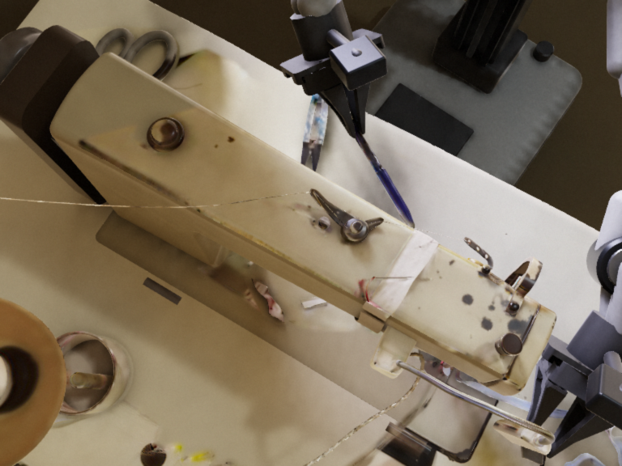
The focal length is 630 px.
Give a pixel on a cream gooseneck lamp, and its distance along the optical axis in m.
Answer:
(539,438), 0.467 m

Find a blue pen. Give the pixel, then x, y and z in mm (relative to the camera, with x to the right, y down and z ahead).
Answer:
(386, 185), at (83, -52, 697)

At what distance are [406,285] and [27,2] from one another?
163.2 cm

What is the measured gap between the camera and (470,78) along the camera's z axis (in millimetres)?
1402

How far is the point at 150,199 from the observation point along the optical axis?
1.802ft

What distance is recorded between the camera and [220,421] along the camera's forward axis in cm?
66.7

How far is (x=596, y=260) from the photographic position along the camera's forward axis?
58.0cm

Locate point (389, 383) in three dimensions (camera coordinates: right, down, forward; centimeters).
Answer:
(8.4, 16.1, 67.7)

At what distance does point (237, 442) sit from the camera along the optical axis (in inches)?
26.02

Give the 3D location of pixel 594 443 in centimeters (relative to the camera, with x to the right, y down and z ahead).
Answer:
(29.6, 22.0, 66.0)

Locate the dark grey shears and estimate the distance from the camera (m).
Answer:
(171,44), 0.774 m

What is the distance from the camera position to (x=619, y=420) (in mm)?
508

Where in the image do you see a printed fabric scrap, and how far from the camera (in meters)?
[274,310], 0.690 meters

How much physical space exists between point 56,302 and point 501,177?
3.212 ft

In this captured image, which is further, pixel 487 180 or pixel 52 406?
pixel 487 180

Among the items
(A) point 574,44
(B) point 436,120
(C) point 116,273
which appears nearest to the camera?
(C) point 116,273

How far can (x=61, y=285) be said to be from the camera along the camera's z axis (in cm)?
70.6

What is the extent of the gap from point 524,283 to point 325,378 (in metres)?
0.277

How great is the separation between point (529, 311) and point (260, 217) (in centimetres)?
21.8

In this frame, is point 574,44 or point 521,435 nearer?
point 521,435

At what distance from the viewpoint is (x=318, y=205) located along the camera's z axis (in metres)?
0.499
